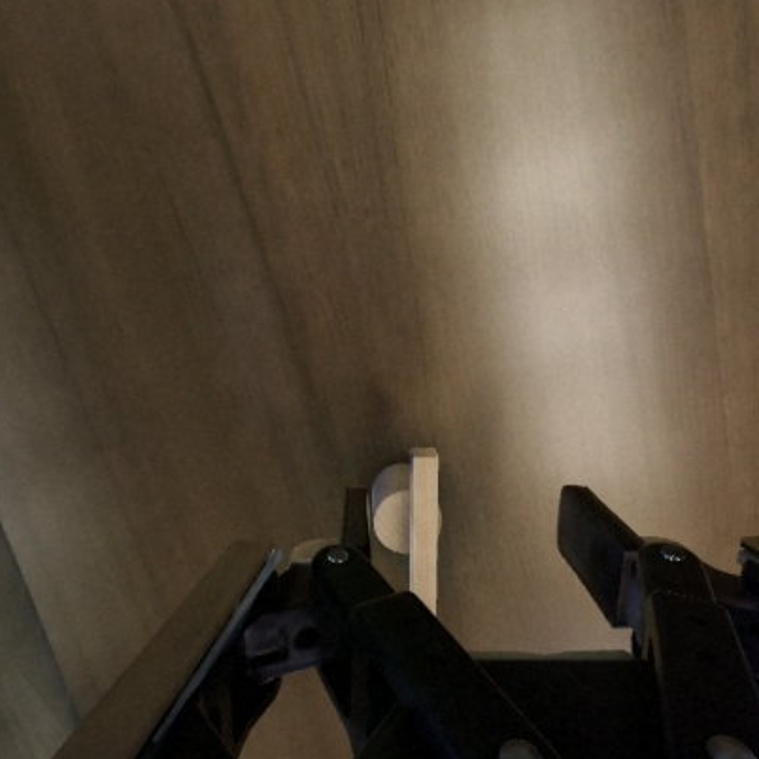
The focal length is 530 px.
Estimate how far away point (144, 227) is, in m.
0.22
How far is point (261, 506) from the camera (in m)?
0.25
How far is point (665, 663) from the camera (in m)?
0.08
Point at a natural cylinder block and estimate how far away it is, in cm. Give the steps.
Position in the image: (393, 491)
Endpoints: (390, 549), (391, 466)
Size in pixels = sqrt((391 - 390)**2 + (549 - 466)**2) = 83 px
Actual size ~ 3.6 cm
Distance = focal length * actual size / size in pixels = 530 * 3.6 / 83 = 23.0 cm
